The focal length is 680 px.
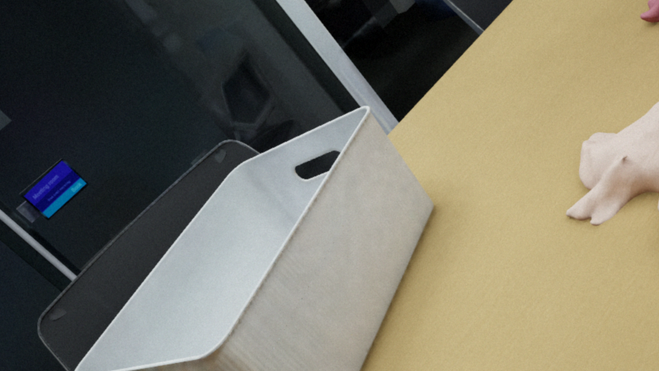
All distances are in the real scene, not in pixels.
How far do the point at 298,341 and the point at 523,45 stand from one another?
678 millimetres

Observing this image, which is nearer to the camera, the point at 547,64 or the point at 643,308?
the point at 643,308

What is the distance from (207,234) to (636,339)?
0.607 meters

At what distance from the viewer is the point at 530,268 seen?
657 millimetres

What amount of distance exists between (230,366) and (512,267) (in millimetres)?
291

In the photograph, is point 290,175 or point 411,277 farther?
point 290,175

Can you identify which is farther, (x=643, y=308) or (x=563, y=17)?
(x=563, y=17)

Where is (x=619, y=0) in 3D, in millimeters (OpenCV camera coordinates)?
(435, -278, 989)

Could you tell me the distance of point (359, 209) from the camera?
76.8cm

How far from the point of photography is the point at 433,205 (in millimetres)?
875

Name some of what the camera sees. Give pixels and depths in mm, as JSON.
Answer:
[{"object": "white plastic basket", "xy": [271, 259], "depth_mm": 1018}]

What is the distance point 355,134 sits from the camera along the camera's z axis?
79.0 cm

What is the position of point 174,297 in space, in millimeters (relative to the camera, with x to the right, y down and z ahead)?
(-200, 144, 898)

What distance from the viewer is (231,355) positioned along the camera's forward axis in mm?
608

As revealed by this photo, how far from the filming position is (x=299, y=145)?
93.7 cm

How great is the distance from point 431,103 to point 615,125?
1.474ft

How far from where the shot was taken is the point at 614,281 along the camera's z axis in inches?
22.43

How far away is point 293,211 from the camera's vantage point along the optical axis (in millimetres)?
1029
